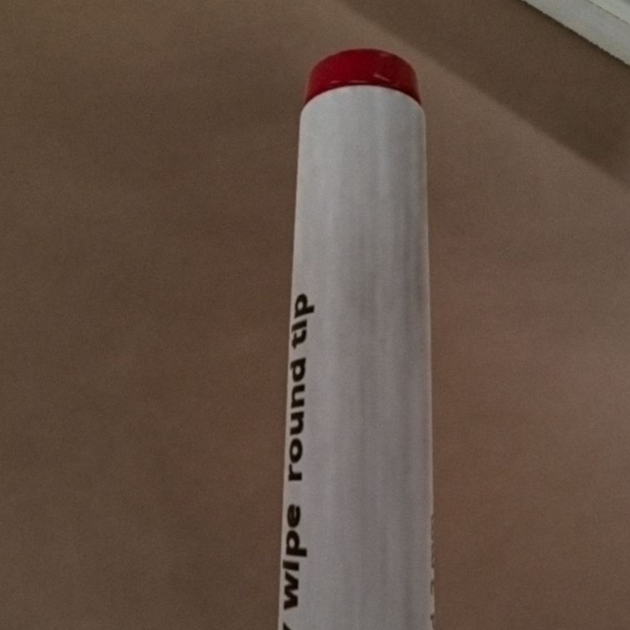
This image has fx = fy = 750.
camera to the pen seen at [368, 382] distance pls
a. 2.8 inches
b. 1.3 inches
c. 1.9 inches
-> a
What's the distance between the pen seen at [368, 382] and pixel [9, 6]?
a. 10.3 inches
b. 4.5 inches
c. 6.8 inches
-> a
How distant is pixel [586, 110] from pixel [514, 212]?
a. 0.4 inches
b. 1.8 inches
c. 0.2 inches
d. 0.9 inches
-> b
Who's farther from the camera here, pixel [535, 505] or pixel [328, 391]?
a. pixel [328, 391]
b. pixel [535, 505]
-> b
Along the viewing direction, how far away is pixel [514, 212]?
a. 9.7 inches
b. 6.1 inches
-> a
Hey, which is nearer the camera, pixel [444, 559] or pixel [586, 110]?
a. pixel [444, 559]
b. pixel [586, 110]
-> a
Which one's further back, pixel [9, 6] or pixel [521, 600]?
a. pixel [9, 6]
b. pixel [521, 600]
-> a
Find the distance between pixel [535, 505] and pixel [521, 600]. In inches, please.
-> 1.1 inches
